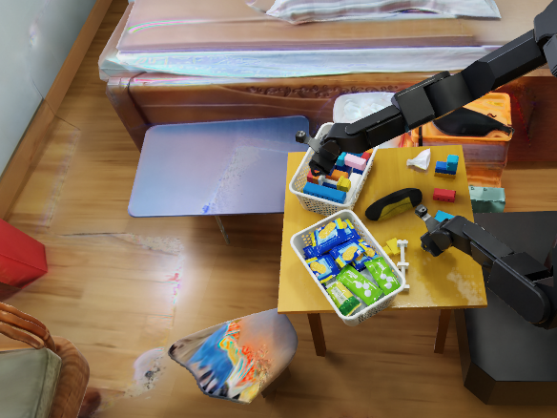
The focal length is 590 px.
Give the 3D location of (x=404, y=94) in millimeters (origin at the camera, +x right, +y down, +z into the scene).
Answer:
(334, -301, 1539)

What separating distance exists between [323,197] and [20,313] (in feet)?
3.187

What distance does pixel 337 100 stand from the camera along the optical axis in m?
2.212

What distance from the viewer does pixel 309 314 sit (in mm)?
1825

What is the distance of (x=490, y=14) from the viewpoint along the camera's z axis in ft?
6.807

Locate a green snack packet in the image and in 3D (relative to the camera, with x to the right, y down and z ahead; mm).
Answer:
(347, 277), at (186, 183, 1572)

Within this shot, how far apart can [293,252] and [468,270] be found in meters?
0.508

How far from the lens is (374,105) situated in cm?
220.8

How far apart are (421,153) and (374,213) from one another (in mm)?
283

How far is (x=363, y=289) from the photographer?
1.547 m

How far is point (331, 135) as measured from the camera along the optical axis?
159.1 centimetres

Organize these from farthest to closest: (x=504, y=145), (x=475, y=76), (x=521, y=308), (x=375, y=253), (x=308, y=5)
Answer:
(x=308, y=5), (x=504, y=145), (x=375, y=253), (x=475, y=76), (x=521, y=308)

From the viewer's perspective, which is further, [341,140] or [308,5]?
[308,5]

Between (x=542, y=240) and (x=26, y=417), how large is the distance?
168.9cm

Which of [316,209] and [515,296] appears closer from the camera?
[515,296]

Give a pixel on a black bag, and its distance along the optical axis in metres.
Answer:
[453,121], 1.981 metres

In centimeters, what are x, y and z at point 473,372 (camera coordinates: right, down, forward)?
(59.6, 50.0, 178.7)

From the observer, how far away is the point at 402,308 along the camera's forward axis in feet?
5.295

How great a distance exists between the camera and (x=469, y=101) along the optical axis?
153.3 cm
